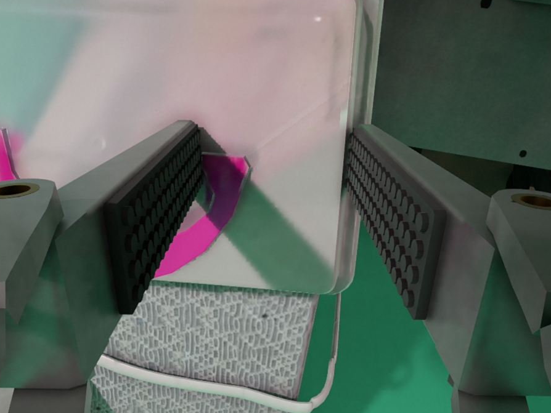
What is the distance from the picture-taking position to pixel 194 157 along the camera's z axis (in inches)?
4.68

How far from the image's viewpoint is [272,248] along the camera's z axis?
0.14 m

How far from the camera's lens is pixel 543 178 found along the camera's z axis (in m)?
0.71

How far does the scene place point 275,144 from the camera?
0.13 m

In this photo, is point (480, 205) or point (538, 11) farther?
point (538, 11)

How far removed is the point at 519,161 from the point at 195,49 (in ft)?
1.83

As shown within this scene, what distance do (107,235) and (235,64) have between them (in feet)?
0.25

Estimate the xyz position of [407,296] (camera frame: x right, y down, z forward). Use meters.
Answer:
(0.023, 0.015, 0.070)

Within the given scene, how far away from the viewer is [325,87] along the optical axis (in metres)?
0.12

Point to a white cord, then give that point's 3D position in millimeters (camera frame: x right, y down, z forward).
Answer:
(281, 405), at (3, 100, 202)

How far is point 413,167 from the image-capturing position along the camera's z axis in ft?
0.27

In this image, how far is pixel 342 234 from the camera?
14.7 centimetres

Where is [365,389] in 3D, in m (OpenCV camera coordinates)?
(0.084, 0.172, 0.378)

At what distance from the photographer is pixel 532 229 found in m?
0.04

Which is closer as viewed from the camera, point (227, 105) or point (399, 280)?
point (399, 280)

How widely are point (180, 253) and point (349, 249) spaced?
6.1 cm

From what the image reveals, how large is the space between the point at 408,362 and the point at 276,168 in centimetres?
36.5

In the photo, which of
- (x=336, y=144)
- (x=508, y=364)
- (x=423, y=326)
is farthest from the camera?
(x=423, y=326)
